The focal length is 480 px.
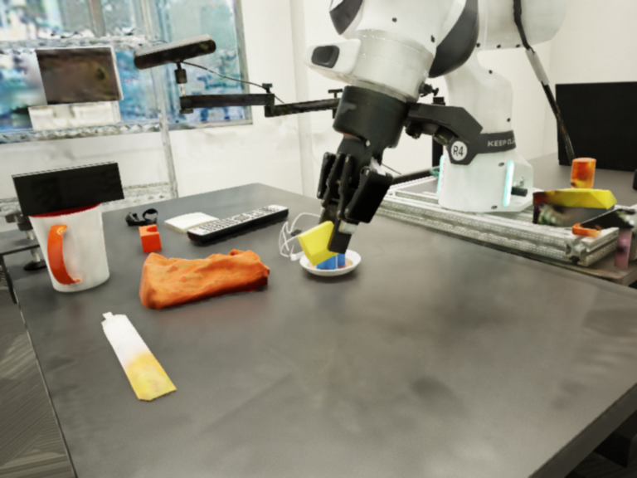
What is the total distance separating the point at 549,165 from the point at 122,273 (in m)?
1.275

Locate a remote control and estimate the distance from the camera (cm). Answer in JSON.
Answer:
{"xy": [255, 217], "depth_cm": 89.4}

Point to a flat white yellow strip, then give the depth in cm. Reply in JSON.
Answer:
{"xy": [133, 362], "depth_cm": 48.0}

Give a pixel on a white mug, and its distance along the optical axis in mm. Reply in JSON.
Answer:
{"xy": [75, 229], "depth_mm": 639}

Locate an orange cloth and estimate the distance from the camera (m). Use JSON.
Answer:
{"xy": [174, 284], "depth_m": 0.610}

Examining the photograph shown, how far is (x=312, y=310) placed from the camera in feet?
1.885

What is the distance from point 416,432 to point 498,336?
0.567 ft

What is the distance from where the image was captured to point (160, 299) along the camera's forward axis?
0.598 m

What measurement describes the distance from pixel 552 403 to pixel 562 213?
47.3 cm

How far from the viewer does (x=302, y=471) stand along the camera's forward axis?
34.2cm

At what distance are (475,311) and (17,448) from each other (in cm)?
167.8

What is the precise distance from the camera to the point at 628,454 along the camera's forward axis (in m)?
1.192

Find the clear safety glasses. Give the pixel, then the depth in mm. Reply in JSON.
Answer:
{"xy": [313, 221], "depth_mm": 845}

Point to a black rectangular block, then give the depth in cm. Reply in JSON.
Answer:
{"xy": [70, 191], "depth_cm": 64.8}

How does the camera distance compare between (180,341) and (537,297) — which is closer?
(180,341)

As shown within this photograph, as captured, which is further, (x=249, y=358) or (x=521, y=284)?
(x=521, y=284)

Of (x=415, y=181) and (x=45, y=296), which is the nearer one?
(x=45, y=296)

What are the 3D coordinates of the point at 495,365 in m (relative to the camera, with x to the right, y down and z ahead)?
(0.164, 0.117, 0.450)

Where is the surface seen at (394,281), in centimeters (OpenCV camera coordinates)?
(10.0, 5.6, 64.0)

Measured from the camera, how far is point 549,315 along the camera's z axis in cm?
53.1

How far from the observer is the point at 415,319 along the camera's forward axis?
1.776ft

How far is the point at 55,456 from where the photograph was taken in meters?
1.548

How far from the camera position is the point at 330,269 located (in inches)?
26.60
